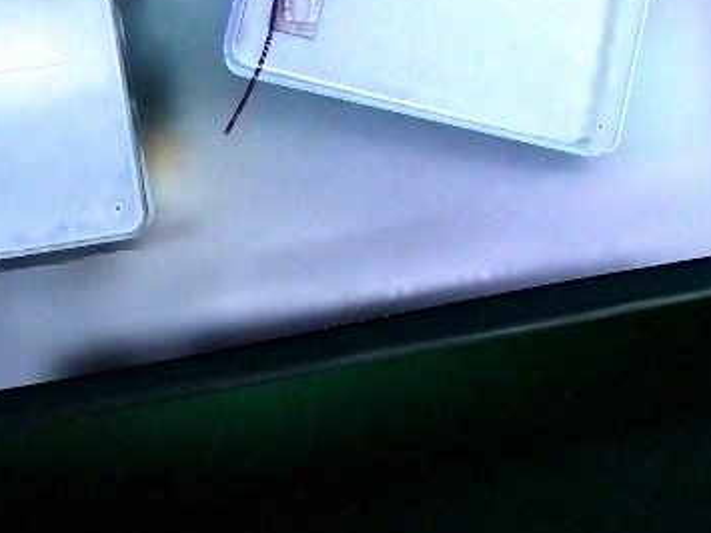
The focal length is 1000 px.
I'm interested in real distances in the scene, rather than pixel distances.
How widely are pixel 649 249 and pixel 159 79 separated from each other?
0.854 feet

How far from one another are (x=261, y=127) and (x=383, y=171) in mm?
64

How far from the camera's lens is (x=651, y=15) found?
1.621 feet

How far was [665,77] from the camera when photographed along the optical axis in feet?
1.627

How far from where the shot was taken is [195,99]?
1.638ft

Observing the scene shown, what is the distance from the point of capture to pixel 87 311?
50.5 cm

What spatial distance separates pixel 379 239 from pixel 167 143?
4.46 inches

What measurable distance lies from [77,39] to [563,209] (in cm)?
24.7

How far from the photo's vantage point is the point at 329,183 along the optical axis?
0.501 m

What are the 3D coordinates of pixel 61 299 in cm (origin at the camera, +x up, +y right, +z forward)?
(-1.4, -13.9, 50.5)

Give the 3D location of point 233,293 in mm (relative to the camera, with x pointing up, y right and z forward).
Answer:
(-12, -58, 504)

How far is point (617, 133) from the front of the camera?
1.518ft

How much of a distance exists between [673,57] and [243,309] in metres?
0.254

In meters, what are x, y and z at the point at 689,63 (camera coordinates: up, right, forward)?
(0.106, 0.174, 0.495)

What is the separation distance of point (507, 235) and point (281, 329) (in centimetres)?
12.2

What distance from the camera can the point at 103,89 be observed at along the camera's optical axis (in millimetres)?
479

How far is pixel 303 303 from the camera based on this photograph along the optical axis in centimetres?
50.4

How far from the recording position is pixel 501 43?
458 millimetres
